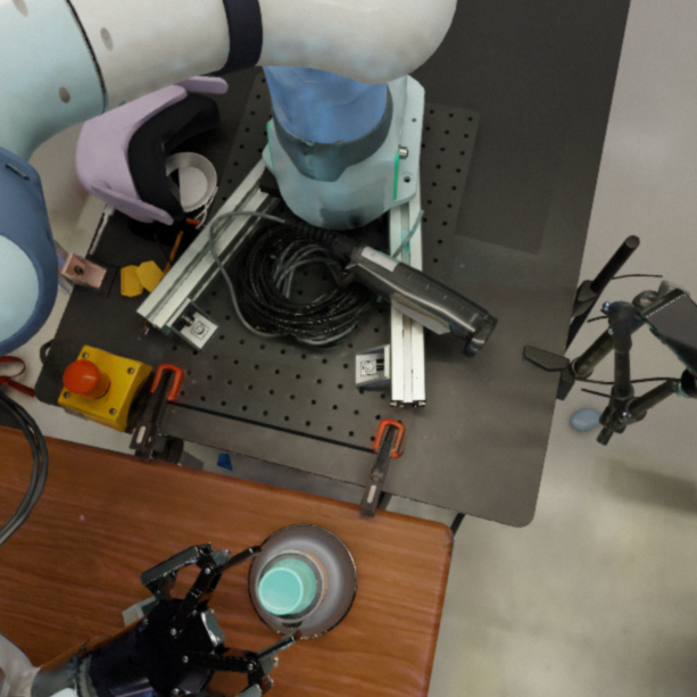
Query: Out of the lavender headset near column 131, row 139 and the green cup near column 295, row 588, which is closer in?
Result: The green cup
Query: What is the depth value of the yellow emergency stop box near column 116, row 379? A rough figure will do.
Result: 76 cm
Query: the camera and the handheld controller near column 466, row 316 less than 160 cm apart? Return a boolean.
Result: True
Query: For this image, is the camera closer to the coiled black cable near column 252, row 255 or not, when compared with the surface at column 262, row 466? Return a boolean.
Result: True
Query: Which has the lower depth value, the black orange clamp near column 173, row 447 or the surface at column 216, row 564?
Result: The surface at column 216, row 564
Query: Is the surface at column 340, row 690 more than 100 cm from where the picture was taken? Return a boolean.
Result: False
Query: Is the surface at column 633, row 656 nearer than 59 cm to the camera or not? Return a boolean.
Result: False
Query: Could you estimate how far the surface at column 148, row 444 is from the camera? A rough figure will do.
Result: 76 cm
